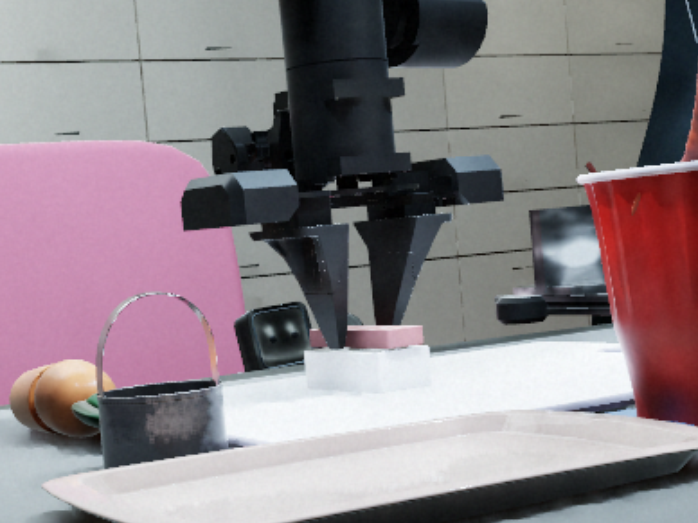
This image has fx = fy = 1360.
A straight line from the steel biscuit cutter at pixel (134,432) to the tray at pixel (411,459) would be 12 centimeters long.
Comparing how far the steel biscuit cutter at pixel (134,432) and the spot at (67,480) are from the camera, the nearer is the spot at (67,480).
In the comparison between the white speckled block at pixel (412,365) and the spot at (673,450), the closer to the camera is the spot at (673,450).
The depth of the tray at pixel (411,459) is 53 centimeters.
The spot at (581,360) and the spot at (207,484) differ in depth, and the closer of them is the spot at (207,484).
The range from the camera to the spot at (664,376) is 56 centimeters.
